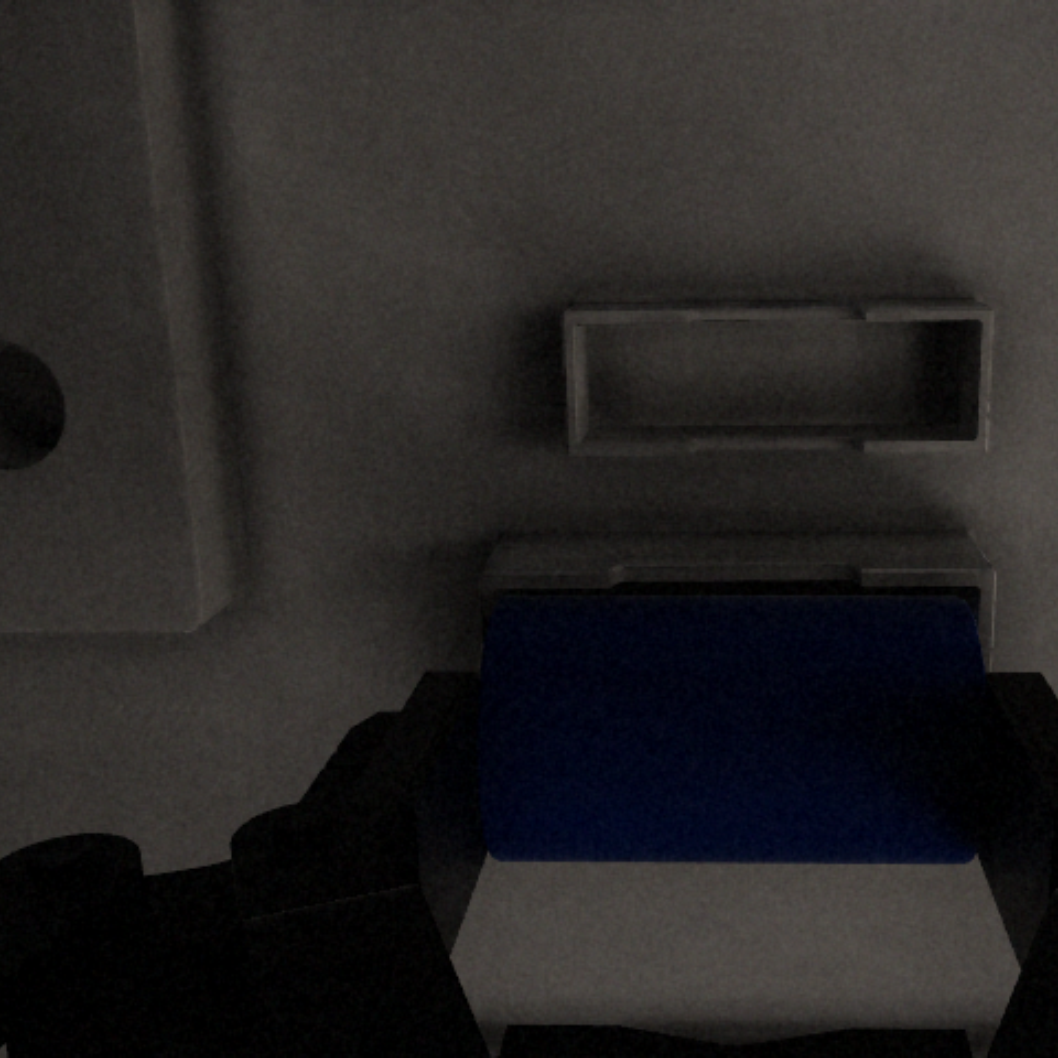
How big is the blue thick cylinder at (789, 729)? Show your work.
Actual size ~ 5.8 cm
Opposite edges: (476, 729), (989, 729)
Size in pixels = 989 - 476 = 513 px
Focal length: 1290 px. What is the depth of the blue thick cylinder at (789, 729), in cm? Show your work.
Depth = focal length * actual size / size in pixels = 1290 * 5.8 / 513 = 14.6 cm
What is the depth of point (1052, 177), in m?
0.170
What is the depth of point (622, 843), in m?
0.150
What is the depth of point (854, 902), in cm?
19.7
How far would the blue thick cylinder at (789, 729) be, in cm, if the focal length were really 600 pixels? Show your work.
Depth = focal length * actual size / size in pixels = 600 * 5.8 / 513 = 6.8 cm
